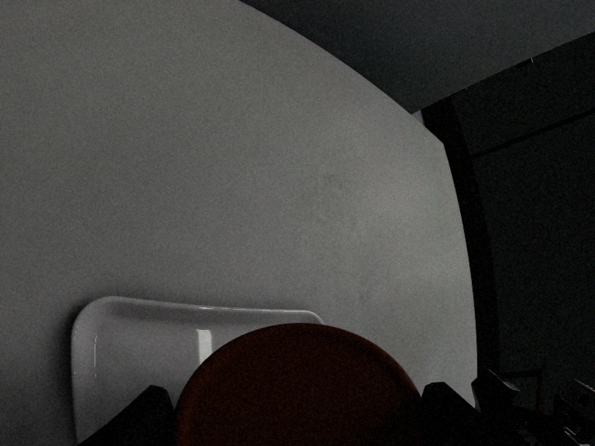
<question>I'd like to know the distance between the point at (239, 331) and the point at (346, 445). Report lengths in m. No need to be exact.</question>
<answer>0.14 m.</answer>
<question>I'd like to know the distance between the point at (497, 28) and the point at (296, 40). Report lengths in m. No need to be exact.</question>
<answer>0.47 m.</answer>
<question>I'd like to know the distance between the point at (307, 398) and the point at (76, 443). Report lengths in m. No need to be exact.</question>
<answer>0.15 m.</answer>
<question>Camera-wise, the point at (497, 28) or the point at (239, 331), which is closer?</question>
<answer>The point at (239, 331).</answer>
<question>Distance of the point at (179, 210) from the lens (m)? No need to be exact.</question>
<answer>0.19 m.</answer>
<question>Say the depth of the point at (307, 398). Report lengths in m. No need to be exact.</question>
<answer>0.08 m.</answer>
<question>Distance of the point at (76, 443) from camera < 0.05 m?</question>
<answer>Nope.</answer>
